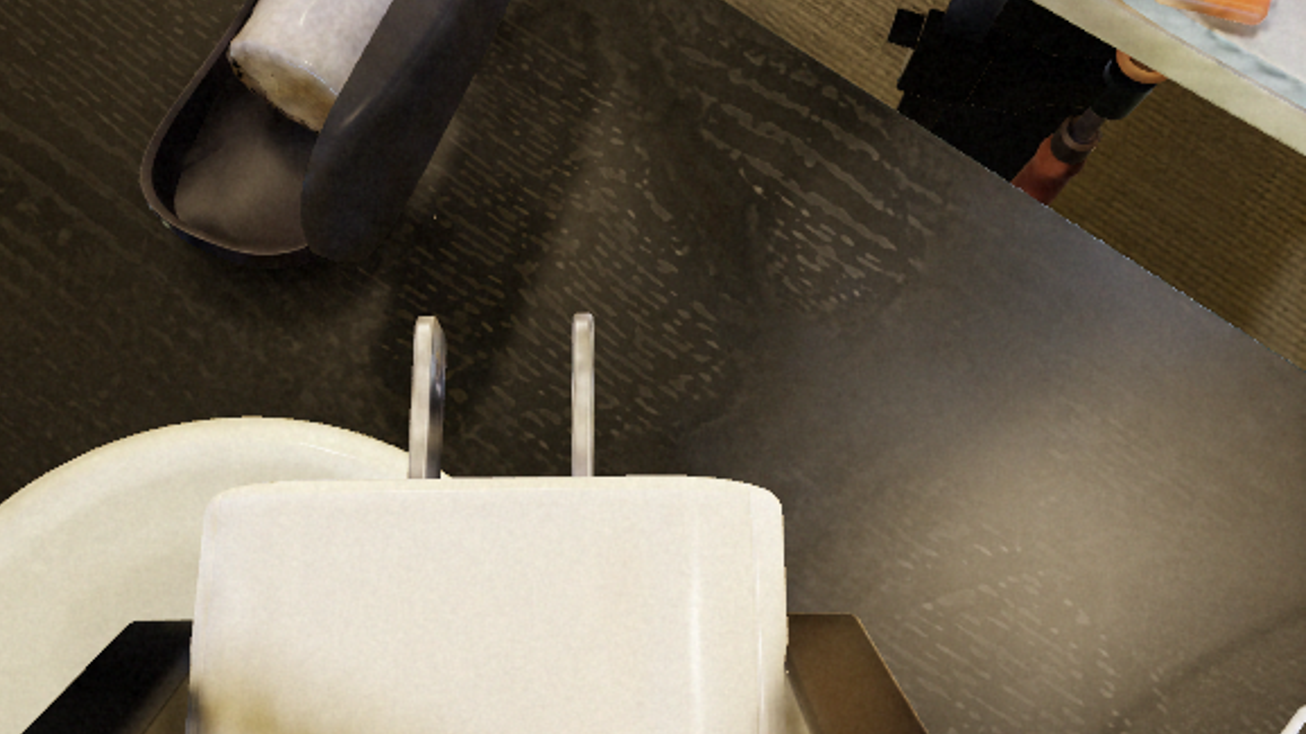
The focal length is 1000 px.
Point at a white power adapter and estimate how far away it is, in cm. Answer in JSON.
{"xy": [602, 708], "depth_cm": 6.1}
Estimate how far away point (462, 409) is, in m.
0.36
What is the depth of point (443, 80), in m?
0.30
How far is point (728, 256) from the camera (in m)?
0.37
